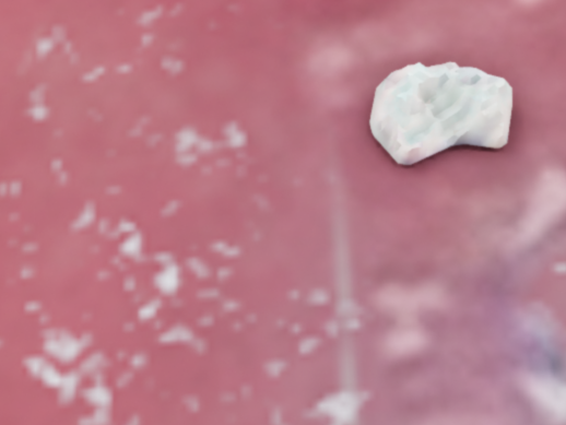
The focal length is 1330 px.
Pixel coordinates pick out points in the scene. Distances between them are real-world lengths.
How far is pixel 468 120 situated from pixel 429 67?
29 millimetres

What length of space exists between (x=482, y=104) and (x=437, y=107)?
0.02 m

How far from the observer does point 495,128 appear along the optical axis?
55.5cm

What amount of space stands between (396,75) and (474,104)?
36 millimetres

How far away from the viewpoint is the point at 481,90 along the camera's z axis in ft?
1.81

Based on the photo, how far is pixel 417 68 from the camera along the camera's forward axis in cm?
55.5

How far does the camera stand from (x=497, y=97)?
55.0 cm

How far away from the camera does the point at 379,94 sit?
1.859ft

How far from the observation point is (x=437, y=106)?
0.56m

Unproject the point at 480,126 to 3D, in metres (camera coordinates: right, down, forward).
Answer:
(0.082, -0.036, 0.554)

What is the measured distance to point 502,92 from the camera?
55.1 centimetres

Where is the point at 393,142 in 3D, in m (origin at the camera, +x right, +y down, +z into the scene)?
(0.047, -0.029, 0.559)

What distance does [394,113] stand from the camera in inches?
21.94

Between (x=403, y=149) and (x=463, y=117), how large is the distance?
2.9 cm

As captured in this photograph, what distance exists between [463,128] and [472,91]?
1.6cm

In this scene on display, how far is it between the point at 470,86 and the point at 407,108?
0.092 ft

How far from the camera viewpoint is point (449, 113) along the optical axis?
56.0 centimetres

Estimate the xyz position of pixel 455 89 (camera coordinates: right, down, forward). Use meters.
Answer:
(0.072, -0.052, 0.556)
